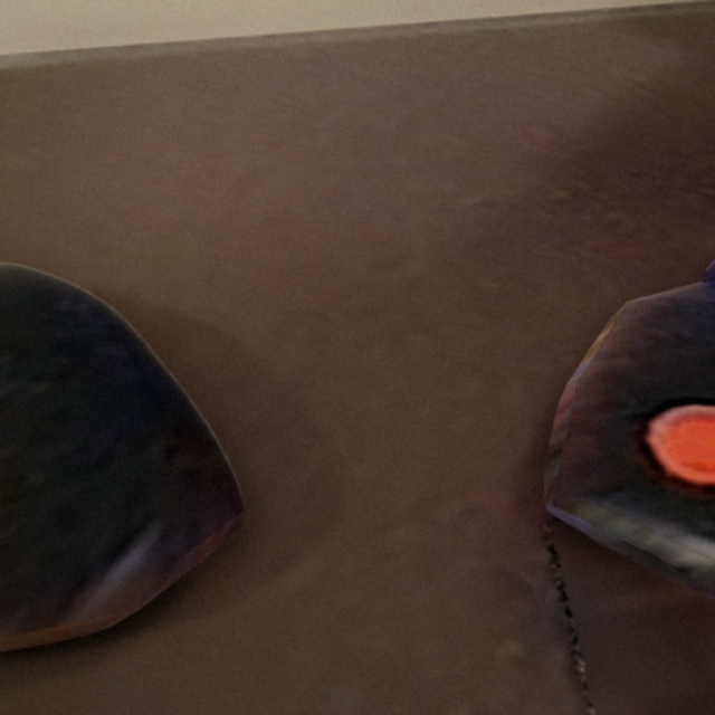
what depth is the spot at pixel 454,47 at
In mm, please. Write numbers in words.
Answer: Four hundred seventy millimetres
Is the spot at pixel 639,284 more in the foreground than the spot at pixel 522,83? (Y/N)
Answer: Y
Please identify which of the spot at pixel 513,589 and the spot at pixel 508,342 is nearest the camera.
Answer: The spot at pixel 513,589
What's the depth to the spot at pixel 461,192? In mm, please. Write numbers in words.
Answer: Three hundred eighty-four millimetres
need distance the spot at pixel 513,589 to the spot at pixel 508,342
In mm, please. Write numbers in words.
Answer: Ninety-three millimetres
